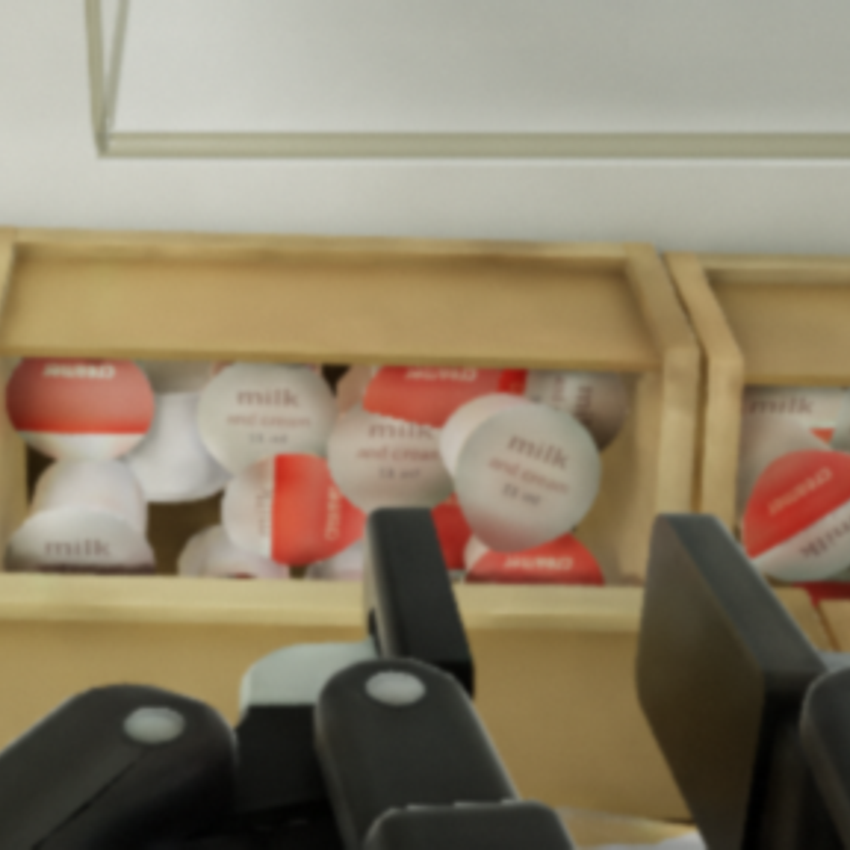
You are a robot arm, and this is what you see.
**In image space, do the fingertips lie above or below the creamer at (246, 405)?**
Below

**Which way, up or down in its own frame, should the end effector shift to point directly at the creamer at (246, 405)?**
Down

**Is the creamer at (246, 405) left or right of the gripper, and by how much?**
Left: 1.2 in

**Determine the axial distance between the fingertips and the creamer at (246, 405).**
7.9 in

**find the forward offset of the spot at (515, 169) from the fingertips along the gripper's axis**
8.9 in

